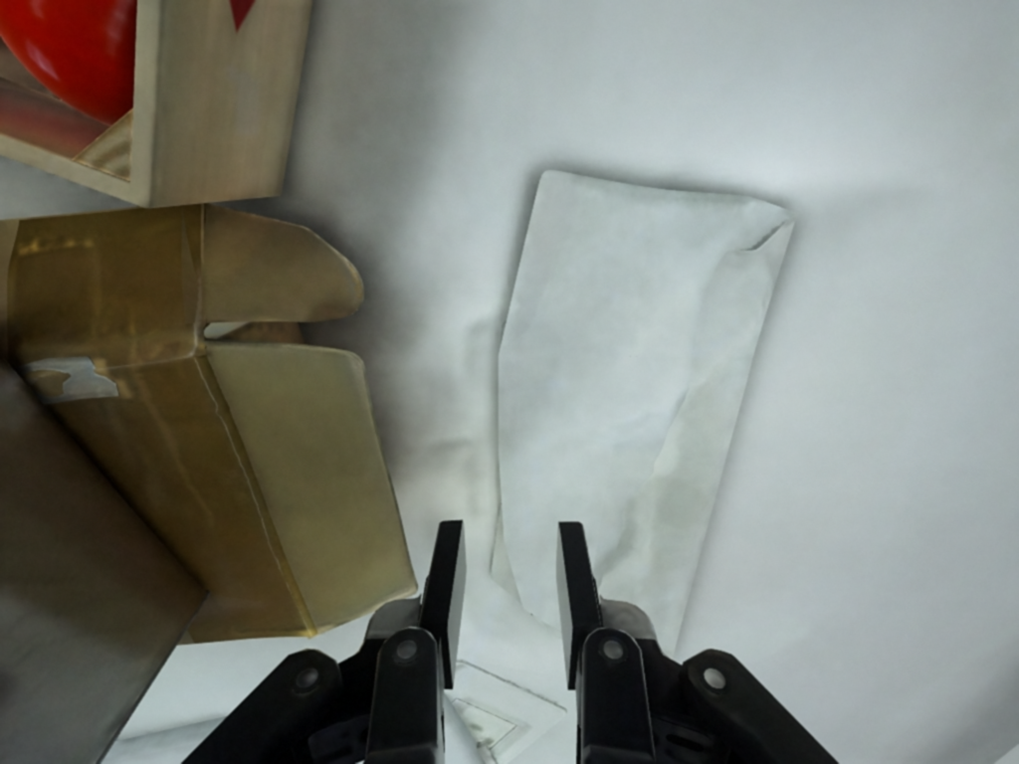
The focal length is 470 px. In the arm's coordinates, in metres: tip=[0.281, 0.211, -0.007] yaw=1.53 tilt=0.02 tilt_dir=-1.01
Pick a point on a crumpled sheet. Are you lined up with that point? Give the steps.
Crumpled sheet: pixel (581, 390)
Where the gripper would land: (511, 449)
Error right in the picture ≈ 0.027 m
Error up in the picture ≈ 0.026 m
Picture right, in the arm's axes = (cos(yaw), sin(yaw)) = (cos(1.53), sin(1.53)) = (0.041, 0.999)
Picture up, in the arm's axes = (-sin(yaw), cos(yaw)) = (-0.999, 0.041)
Move = error right · picture right + error up · picture up = 0.027 · (0.041, 0.999) + 0.026 · (-0.999, 0.041) = (-0.025, 0.028) m
Goal = tip + move = (0.281, 0.211) + (-0.025, 0.028) = (0.256, 0.239) m
Length of the move = √((-0.025)² + 0.028²) = 0.038 m
Lined up (within 0.02 m)? 0.038 ≥ 0.02, so no
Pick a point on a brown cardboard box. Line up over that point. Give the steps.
Brown cardboard box: pixel (248, 401)
Where the gripper would land: (511, 449)
Error right in the picture ≈ -0.074 m
Error up in the picture ≈ 0.042 m
Picture right, in the arm's axes = (cos(yaw), sin(yaw)) = (cos(1.53), sin(1.53)) = (0.041, 0.999)
Picture up, in the arm's axes = (-sin(yaw), cos(yaw)) = (-0.999, 0.041)
Move = error right · picture right + error up · picture up = -0.074 · (0.041, 0.999) + 0.042 · (-0.999, 0.041) = (-0.045, -0.072) m
Goal = tip + move = (0.281, 0.211) + (-0.045, -0.072) = (0.236, 0.139) m
Length of the move = √((-0.045)² + (-0.072)²) = 0.085 m
Lined up already (within 0.02 m)? 0.085 ≥ 0.02, so no
